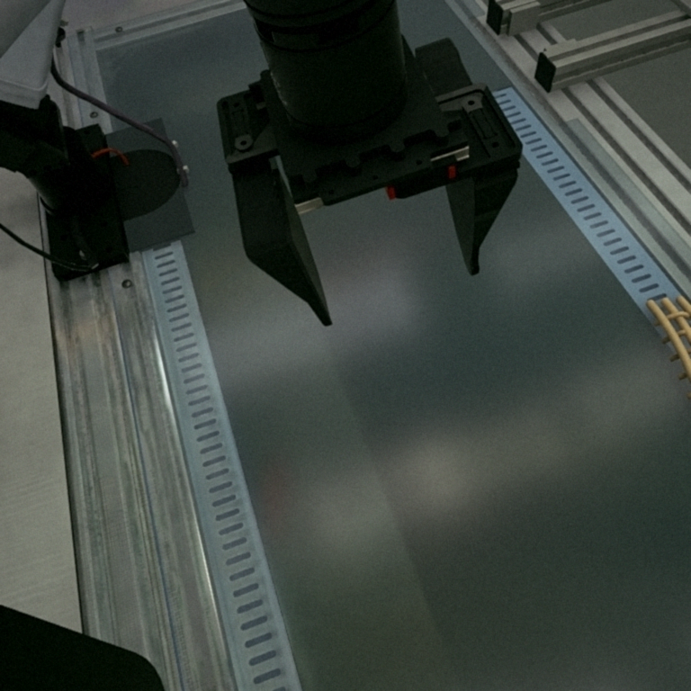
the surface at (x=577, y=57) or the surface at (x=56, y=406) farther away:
The surface at (x=577, y=57).
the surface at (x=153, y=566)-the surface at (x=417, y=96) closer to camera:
The surface at (x=417, y=96).
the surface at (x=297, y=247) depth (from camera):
10.8 inches.
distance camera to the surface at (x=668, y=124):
64.6 inches.
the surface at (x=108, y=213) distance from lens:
22.5 inches.
